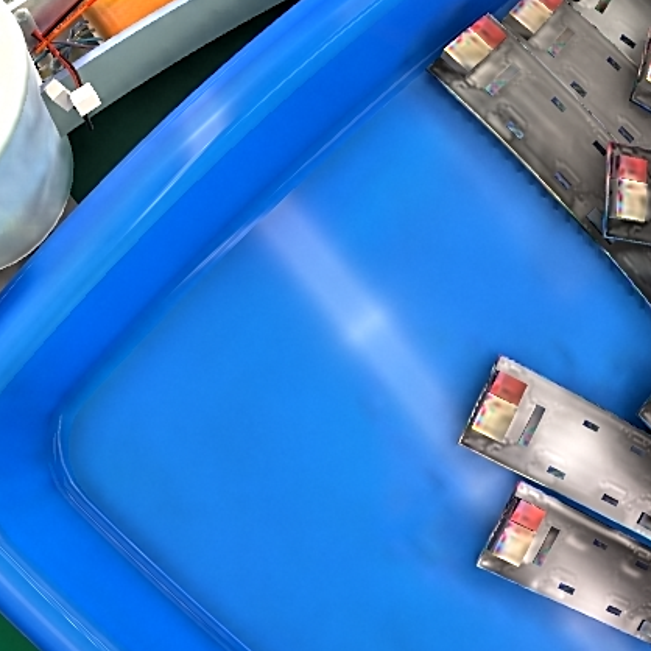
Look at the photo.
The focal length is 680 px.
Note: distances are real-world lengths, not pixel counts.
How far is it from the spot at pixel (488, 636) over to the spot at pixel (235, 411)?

8.3 cm.

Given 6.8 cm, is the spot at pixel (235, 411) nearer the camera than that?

No.

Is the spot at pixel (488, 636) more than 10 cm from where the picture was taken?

Yes.

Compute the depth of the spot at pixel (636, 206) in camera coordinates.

14.3 cm.

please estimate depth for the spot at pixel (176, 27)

14.2 cm.

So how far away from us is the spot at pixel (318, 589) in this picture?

15.0 cm.

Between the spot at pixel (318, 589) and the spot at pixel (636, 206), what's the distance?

11.5 cm.

